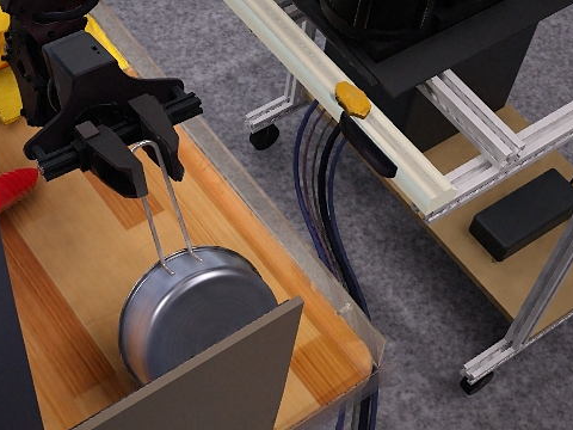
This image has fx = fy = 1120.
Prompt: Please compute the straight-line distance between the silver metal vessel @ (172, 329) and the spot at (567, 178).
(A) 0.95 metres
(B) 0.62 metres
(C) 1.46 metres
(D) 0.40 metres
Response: A

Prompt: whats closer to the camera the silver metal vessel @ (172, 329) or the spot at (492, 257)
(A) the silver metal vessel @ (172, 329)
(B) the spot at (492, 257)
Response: A

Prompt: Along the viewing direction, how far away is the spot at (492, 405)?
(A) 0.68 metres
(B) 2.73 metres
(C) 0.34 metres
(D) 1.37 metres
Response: D

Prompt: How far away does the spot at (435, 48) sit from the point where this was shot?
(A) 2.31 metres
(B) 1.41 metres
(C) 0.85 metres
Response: C

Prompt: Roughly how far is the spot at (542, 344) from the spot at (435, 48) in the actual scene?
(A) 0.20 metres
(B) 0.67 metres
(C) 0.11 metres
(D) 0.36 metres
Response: B

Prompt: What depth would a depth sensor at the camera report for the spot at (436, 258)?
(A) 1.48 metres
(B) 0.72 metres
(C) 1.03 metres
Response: A

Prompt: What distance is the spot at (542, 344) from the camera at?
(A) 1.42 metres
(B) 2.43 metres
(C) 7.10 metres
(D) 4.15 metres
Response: A

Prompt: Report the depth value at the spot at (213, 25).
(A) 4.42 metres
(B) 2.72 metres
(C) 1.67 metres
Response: C

